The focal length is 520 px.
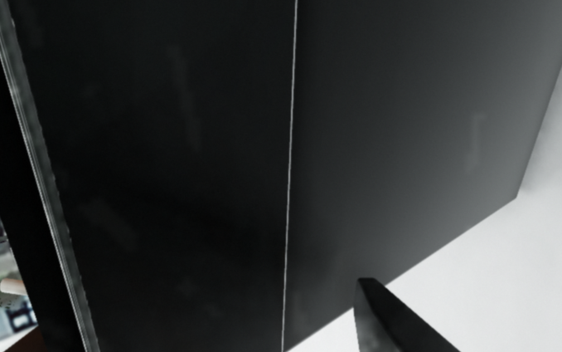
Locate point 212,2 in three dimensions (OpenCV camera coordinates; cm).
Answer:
(-0.8, -2.1, 6.2)

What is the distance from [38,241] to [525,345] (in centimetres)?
19.0

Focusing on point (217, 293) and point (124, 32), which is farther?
point (217, 293)

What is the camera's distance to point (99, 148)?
0.06 meters

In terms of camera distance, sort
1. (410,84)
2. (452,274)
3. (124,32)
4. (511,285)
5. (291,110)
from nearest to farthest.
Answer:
(124,32) < (291,110) < (410,84) < (511,285) < (452,274)

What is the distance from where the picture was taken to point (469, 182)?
150mm

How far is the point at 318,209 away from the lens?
4.29 inches

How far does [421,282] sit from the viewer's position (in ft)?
0.79

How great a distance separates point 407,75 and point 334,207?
1.23 inches

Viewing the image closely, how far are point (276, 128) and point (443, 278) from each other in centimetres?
17.3

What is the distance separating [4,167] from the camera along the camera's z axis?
0.203 ft

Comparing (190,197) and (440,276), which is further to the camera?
(440,276)

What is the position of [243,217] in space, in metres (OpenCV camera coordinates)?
(-0.006, 0.007, 0.083)

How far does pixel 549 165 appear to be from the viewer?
0.17m

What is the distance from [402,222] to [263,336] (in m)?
0.05

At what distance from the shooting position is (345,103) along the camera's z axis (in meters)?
0.10

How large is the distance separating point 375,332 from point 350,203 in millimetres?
28

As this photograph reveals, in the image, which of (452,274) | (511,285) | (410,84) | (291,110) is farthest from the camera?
(452,274)

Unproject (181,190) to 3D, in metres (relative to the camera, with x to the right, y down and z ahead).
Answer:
(-0.014, 0.002, 0.073)

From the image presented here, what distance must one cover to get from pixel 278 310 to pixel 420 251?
2.52 inches

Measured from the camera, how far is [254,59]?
0.07 m

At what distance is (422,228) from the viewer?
145 mm
